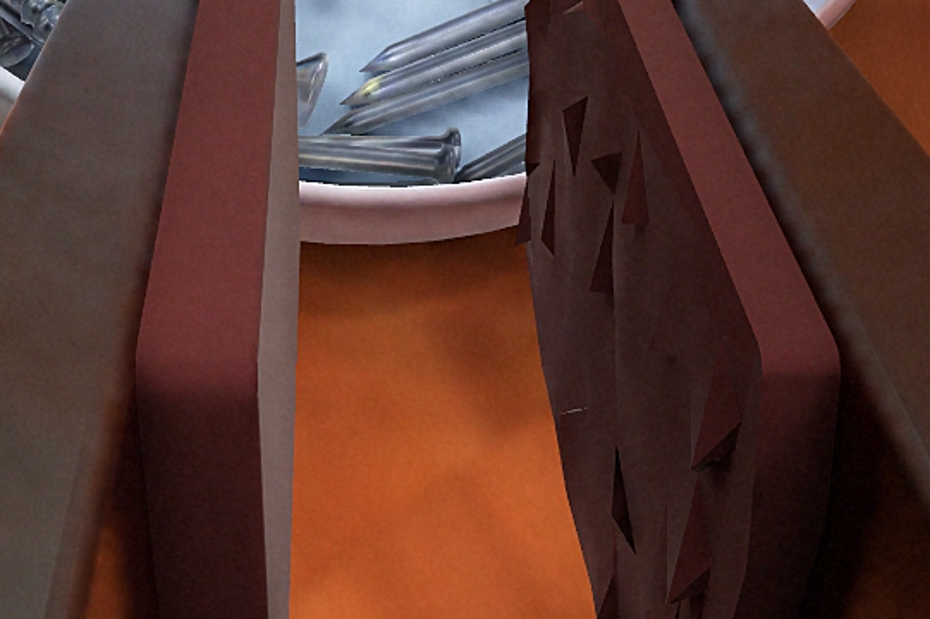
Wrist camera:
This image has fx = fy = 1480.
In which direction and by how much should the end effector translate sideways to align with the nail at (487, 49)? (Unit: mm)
Right by 8 mm
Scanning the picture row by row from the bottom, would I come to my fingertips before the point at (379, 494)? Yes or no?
No
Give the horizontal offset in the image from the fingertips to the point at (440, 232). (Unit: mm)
Right by 4 mm
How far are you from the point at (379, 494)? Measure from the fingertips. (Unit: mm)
48 mm
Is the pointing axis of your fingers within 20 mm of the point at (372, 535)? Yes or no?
No
